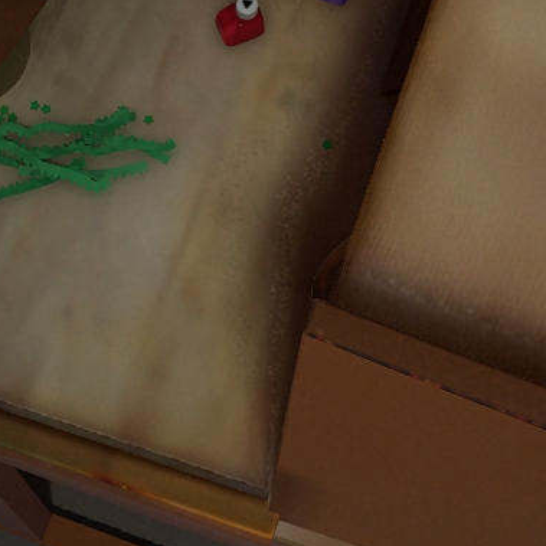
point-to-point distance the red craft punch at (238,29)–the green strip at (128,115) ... 97mm
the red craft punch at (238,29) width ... 32mm
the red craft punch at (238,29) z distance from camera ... 961mm
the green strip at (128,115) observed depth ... 961mm
